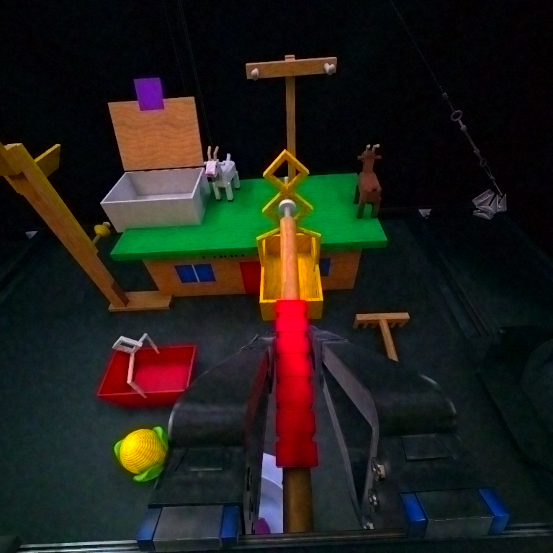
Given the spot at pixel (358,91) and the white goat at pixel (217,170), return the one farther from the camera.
The spot at pixel (358,91)
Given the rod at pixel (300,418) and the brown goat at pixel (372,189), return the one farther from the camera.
The brown goat
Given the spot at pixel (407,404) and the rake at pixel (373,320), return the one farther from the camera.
The rake at pixel (373,320)
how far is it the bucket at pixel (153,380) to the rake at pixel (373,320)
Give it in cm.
About 33 cm
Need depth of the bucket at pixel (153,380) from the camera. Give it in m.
About 0.38 m
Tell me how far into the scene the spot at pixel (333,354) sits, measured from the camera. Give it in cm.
About 10 cm
